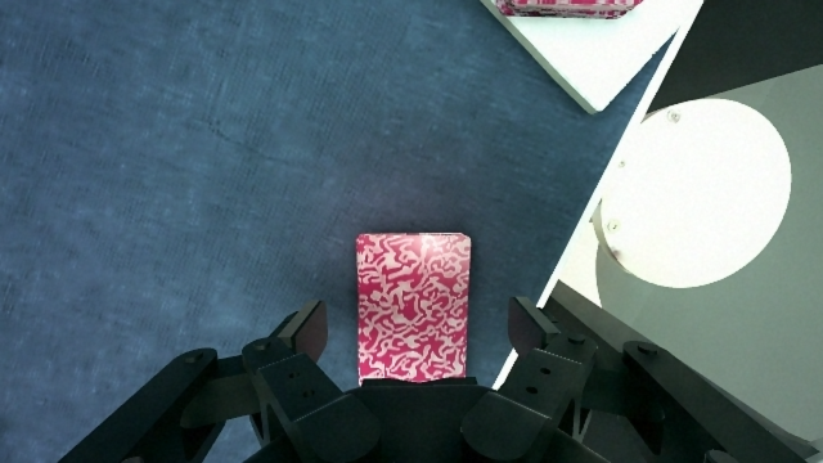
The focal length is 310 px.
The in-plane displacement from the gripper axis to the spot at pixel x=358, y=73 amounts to 30 millimetres left and 116 millimetres up.
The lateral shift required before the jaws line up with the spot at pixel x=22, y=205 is 210 millimetres left.
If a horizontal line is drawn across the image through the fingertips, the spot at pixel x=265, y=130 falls above it.
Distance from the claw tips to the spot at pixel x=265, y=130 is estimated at 120 millimetres.
